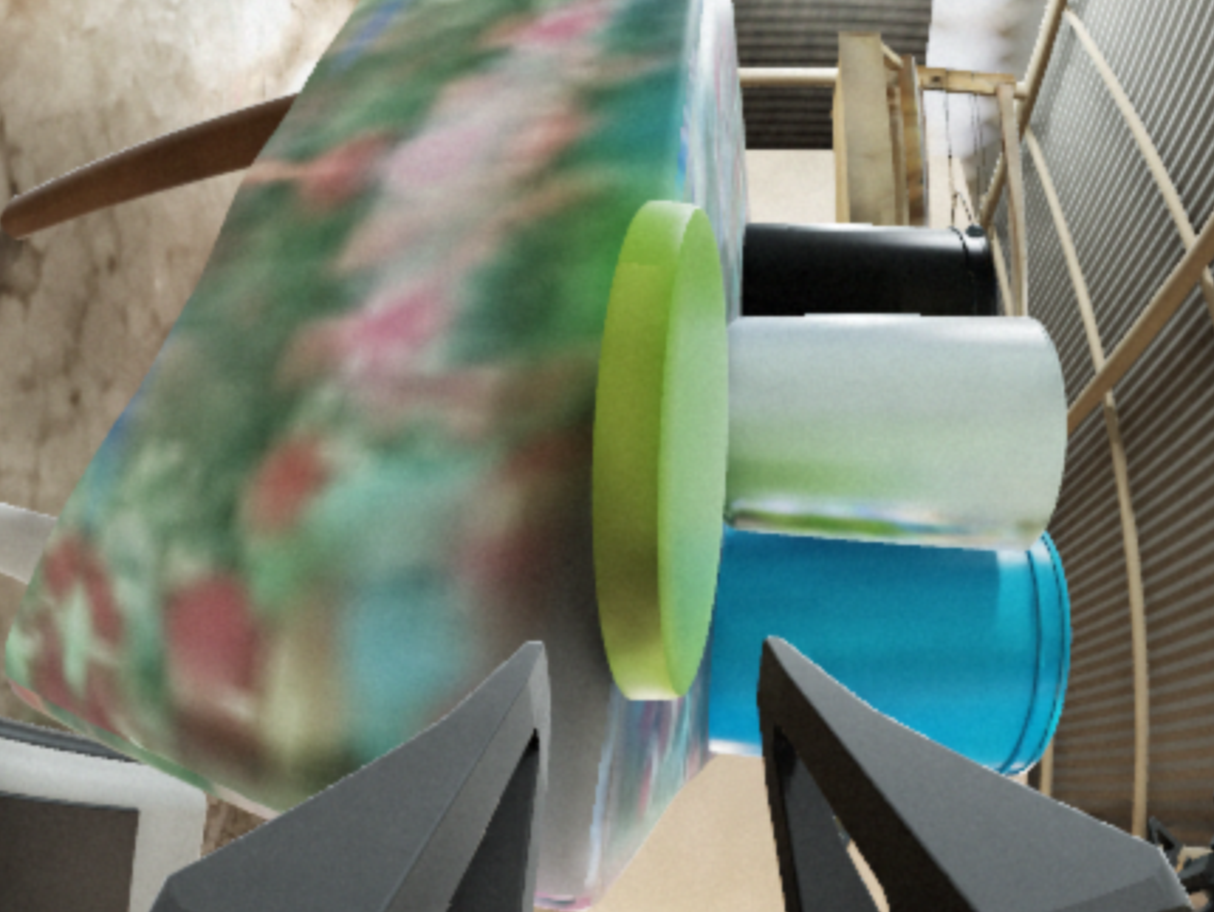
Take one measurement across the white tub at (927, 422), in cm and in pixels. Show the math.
Physical size: about 11.8 cm
Opposite edges: (893, 541), (897, 316)
Size in pixels = sqrt((897 - 893)^2 + (541 - 316)^2) = 225 px
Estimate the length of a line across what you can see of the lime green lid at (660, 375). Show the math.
Physical size: about 11.4 cm
Opposite edges: (660, 201), (660, 699)
Size in pixels = 699 - 201 = 498 px
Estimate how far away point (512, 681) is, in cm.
8.8
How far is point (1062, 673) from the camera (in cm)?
32.7
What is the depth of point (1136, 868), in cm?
3.6
